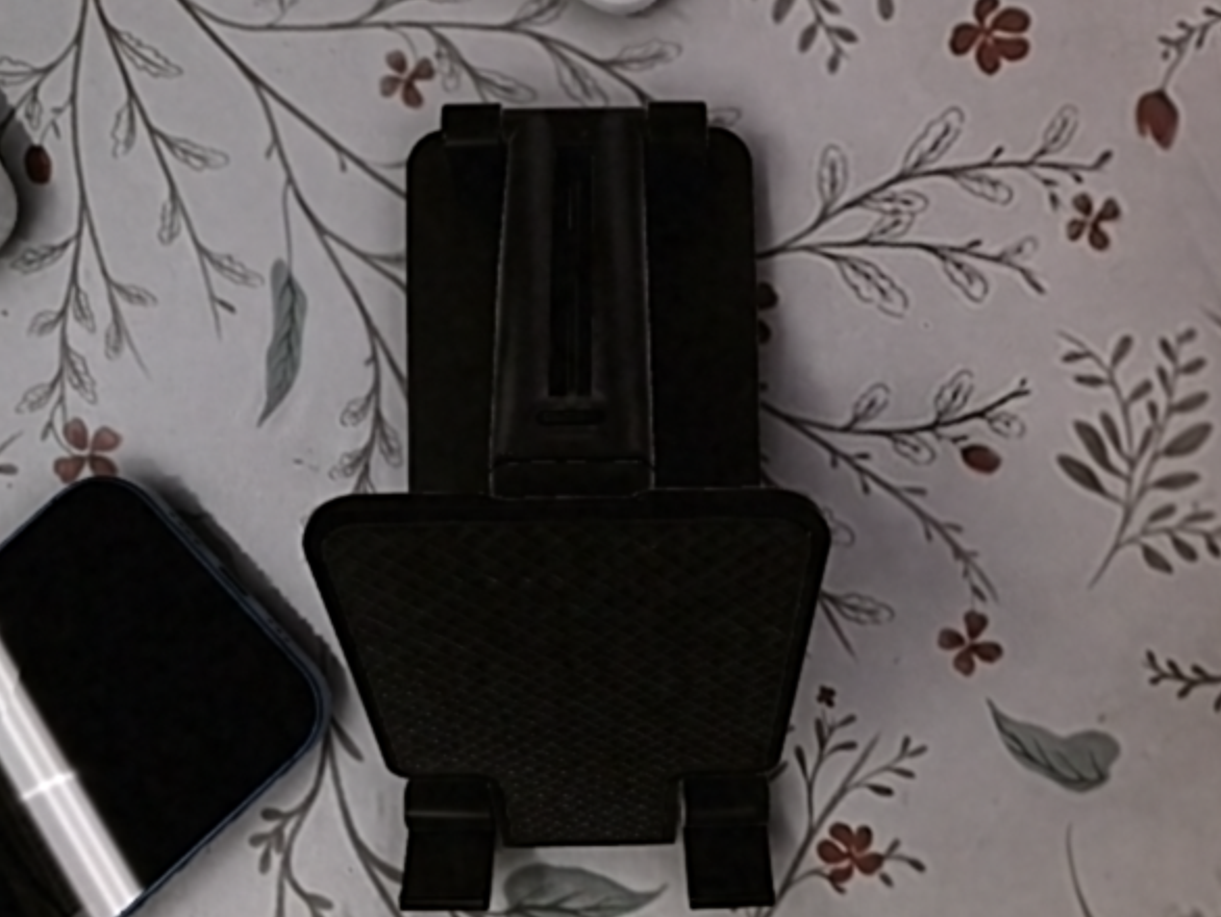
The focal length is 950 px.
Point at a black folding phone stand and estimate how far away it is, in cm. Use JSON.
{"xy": [559, 257], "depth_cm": 16.3}
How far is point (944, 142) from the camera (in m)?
0.201
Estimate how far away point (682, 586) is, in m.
0.130
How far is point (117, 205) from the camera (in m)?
0.200
